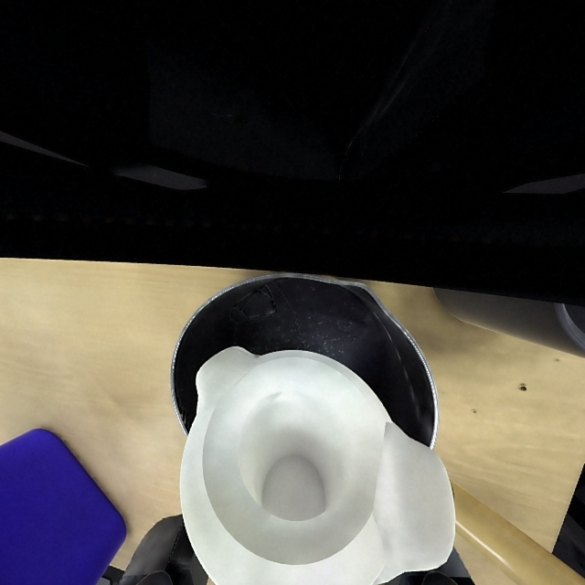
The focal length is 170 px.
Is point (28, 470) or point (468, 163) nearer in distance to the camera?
point (468, 163)

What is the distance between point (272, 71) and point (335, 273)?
0.367ft

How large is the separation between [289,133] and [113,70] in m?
0.079

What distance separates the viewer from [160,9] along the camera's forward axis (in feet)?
0.260

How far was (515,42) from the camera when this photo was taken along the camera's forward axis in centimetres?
7.2

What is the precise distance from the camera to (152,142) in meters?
0.067

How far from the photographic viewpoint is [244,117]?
0.243ft

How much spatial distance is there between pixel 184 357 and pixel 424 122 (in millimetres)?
165

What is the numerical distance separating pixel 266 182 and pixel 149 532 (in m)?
0.102

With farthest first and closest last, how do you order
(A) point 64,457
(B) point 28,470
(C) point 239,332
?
(A) point 64,457, (B) point 28,470, (C) point 239,332

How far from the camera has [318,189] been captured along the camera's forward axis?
0.056 ft

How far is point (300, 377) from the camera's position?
0.308 ft

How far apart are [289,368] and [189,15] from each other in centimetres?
18.3

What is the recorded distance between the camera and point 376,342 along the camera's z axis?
16.4 cm

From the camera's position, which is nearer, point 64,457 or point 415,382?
point 415,382

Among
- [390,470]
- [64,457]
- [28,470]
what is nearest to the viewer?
[390,470]

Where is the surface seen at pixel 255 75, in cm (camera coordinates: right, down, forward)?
(-1.6, -9.3, 7.4)

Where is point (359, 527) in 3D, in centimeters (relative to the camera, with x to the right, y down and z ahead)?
(1.7, 6.0, 4.4)

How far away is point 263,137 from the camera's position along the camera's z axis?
7.7 cm

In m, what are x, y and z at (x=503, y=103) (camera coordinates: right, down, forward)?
(0.093, -0.084, 0.076)

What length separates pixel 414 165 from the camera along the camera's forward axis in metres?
0.100

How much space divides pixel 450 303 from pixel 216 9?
0.224 m

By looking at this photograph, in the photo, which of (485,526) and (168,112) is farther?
(485,526)
